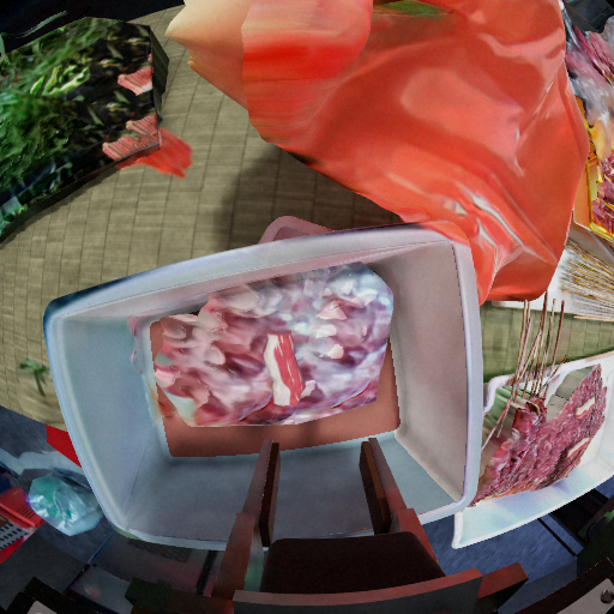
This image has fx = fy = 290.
What's the distance from my viewpoint to the point at (597,308)? 288 mm.
Identify whichever of the point at (292,278) and the plastic bag at (70,511) lies farther from the camera. The plastic bag at (70,511).
How far from the plastic bag at (70,511) is the meat slice at (277,354)? 1756 mm.
Tell me the distance from the viewpoint to the meat slice at (277,354). 185 mm.
How far back from the lens is the point at (463,169)? 127 mm.
Depth check: which is nearer the camera, the point at (268,441) or the point at (446,441)? The point at (268,441).
Which object, the point at (294,116) or the point at (120,143), has more distance to the camera? The point at (120,143).
